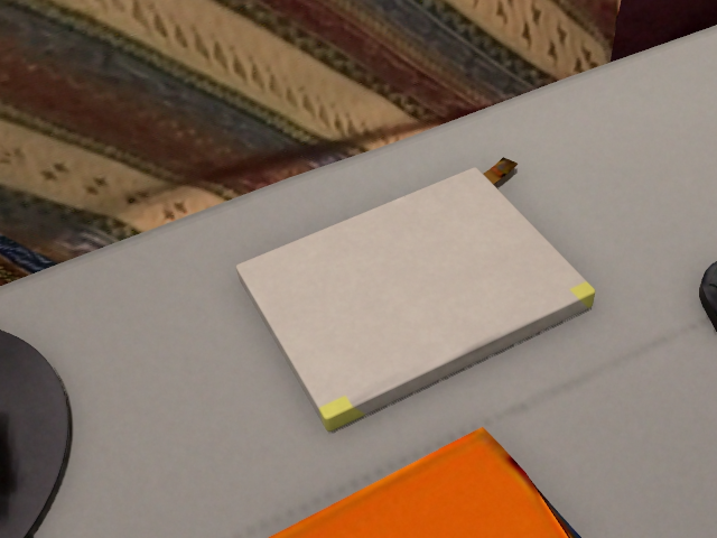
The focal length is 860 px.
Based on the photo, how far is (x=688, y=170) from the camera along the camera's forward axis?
0.240 m

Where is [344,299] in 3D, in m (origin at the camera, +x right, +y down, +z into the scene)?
(-0.003, 0.008, 0.210)

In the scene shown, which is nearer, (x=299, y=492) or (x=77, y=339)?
(x=299, y=492)

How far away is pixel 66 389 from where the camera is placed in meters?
0.207

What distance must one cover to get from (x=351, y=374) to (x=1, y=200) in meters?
0.346

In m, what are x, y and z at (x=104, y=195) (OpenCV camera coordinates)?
(-0.147, -0.042, 0.497)

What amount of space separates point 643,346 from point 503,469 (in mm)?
69

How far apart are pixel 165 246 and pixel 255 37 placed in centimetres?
26.3

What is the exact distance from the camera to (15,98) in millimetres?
437

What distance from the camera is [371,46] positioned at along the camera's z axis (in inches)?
19.84

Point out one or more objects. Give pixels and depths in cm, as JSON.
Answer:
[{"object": "white battery", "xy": [392, 296], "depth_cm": 21.0}]

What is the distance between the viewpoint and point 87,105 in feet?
1.497

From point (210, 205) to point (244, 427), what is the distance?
35.2 cm

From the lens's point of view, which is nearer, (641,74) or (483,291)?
(483,291)

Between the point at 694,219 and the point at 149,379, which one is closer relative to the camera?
the point at 149,379

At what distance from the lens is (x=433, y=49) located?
1.721 feet

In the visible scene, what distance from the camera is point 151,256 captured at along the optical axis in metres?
0.235

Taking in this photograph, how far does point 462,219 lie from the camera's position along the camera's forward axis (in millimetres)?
225
